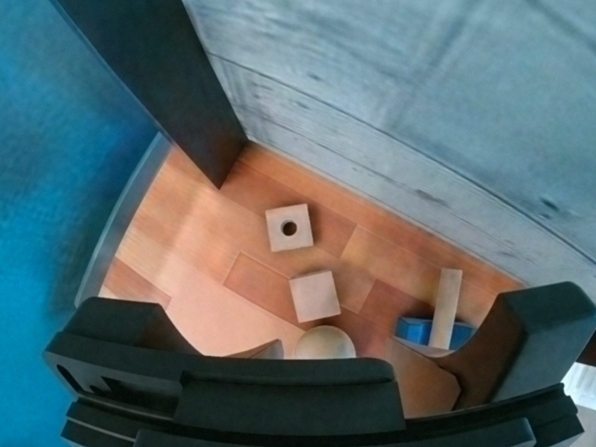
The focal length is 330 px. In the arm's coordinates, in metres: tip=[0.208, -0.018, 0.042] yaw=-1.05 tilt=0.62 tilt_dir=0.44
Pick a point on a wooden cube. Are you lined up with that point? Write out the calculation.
Wooden cube: pixel (316, 294)
Going straight down, the gripper lands at: (327, 316)
Error right in the picture ≈ -0.008 m
Error up in the picture ≈ 0.021 m
Picture right, in the arm's axes = (cos(yaw), sin(yaw)) = (cos(-1.05), sin(-1.05)) = (0.498, -0.867)
Picture up, in the arm's axes = (-sin(yaw), cos(yaw)) = (0.867, 0.498)
Move = error right * picture right + error up * picture up = -0.008 * (0.498, -0.867) + 0.021 * (0.867, 0.498) = (0.014, 0.017) m
Goal = tip + move = (0.208, -0.018) + (0.014, 0.017) = (0.222, -0.001) m
Length of the move = sqrt(0.014^2 + 0.017^2) = 0.022 m
Lined up (within 0.02 m)? 0.022 >= 0.02, so no
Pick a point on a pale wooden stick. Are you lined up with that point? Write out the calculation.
Pale wooden stick: pixel (440, 336)
Going straight down, the gripper lands at: (327, 316)
Error right in the picture ≈ 0.077 m
Error up in the picture ≈ -0.016 m
Picture right, in the arm's axes = (cos(yaw), sin(yaw)) = (cos(-1.05), sin(-1.05)) = (0.498, -0.867)
Picture up, in the arm's axes = (-sin(yaw), cos(yaw)) = (0.867, 0.498)
Move = error right * picture right + error up * picture up = 0.077 * (0.498, -0.867) + (-0.016) * (0.867, 0.498) = (0.024, -0.075) m
Goal = tip + move = (0.208, -0.018) + (0.024, -0.075) = (0.232, -0.093) m
Length of the move = sqrt(0.024^2 + (-0.075)^2) = 0.079 m
Lined up (within 0.02 m)? 0.079 >= 0.02, so no
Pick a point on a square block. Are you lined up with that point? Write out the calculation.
Square block: pixel (275, 216)
Going straight down, the gripper lands at: (327, 316)
Error right in the picture ≈ -0.034 m
Error up in the picture ≈ 0.074 m
Picture right, in the arm's axes = (cos(yaw), sin(yaw)) = (cos(-1.05), sin(-1.05)) = (0.498, -0.867)
Picture up, in the arm's axes = (-sin(yaw), cos(yaw)) = (0.867, 0.498)
Move = error right * picture right + error up * picture up = -0.034 * (0.498, -0.867) + 0.074 * (0.867, 0.498) = (0.047, 0.066) m
Goal = tip + move = (0.208, -0.018) + (0.047, 0.066) = (0.255, 0.048) m
Length of the move = sqrt(0.047^2 + 0.066^2) = 0.081 m
Lined up (within 0.02 m)? 0.081 >= 0.02, so no
